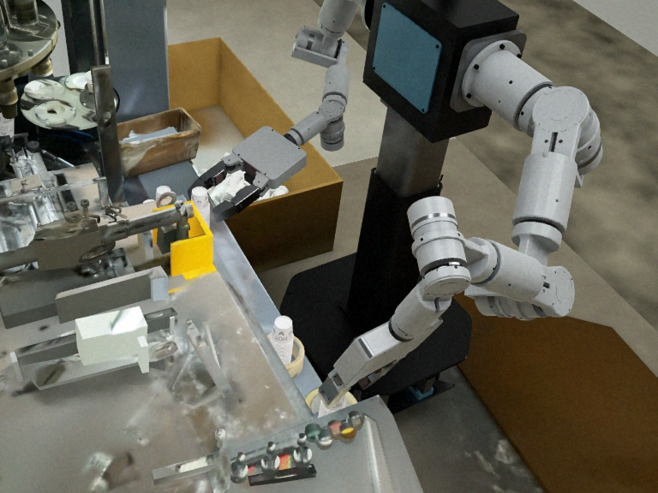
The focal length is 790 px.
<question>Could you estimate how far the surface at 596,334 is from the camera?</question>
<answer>Approximately 2.79 m.</answer>
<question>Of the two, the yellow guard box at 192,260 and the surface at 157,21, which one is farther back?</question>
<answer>The surface at 157,21.</answer>
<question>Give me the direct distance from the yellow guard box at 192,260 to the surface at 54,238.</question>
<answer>Approximately 0.28 m.</answer>
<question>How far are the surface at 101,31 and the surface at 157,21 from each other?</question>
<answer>Approximately 0.14 m.</answer>
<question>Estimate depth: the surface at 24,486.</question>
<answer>Approximately 1.22 m.</answer>
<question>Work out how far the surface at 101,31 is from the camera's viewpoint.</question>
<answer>Approximately 2.00 m.</answer>
